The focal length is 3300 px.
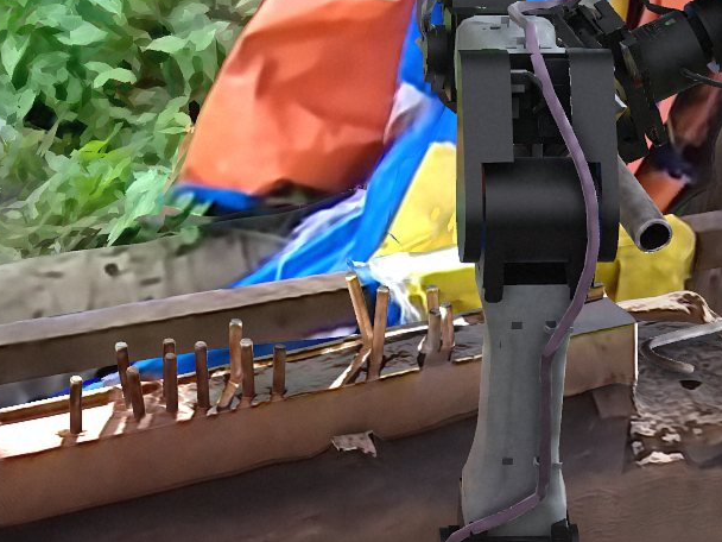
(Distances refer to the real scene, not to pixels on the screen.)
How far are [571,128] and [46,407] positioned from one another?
0.56 m

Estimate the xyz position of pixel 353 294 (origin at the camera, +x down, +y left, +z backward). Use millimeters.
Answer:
(17, 6, -2383)

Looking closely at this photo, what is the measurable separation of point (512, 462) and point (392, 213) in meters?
1.45

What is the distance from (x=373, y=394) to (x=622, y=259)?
73.0cm

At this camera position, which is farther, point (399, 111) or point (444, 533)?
point (399, 111)

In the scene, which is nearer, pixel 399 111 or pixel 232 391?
pixel 232 391

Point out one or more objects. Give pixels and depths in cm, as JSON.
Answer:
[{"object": "small wood chip", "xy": [350, 441], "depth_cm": 237.0}, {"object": "curved beige-grey hook", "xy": [678, 334], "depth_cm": 251.1}, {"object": "long pegged rack", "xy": [92, 442], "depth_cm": 230.0}]

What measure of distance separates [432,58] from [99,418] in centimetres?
37.8

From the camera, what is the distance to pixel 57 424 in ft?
7.61

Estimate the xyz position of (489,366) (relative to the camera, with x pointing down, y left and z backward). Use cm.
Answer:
(5.8, -7.8, -198.9)

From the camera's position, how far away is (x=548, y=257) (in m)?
1.94

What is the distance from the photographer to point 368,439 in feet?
7.79

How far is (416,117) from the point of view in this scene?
3.55 m

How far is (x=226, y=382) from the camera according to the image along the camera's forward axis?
2365 mm

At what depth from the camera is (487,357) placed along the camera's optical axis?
2.00 metres

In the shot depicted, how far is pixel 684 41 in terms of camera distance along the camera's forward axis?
243.2 centimetres

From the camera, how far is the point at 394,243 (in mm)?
3466

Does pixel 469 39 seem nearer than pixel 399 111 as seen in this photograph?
Yes
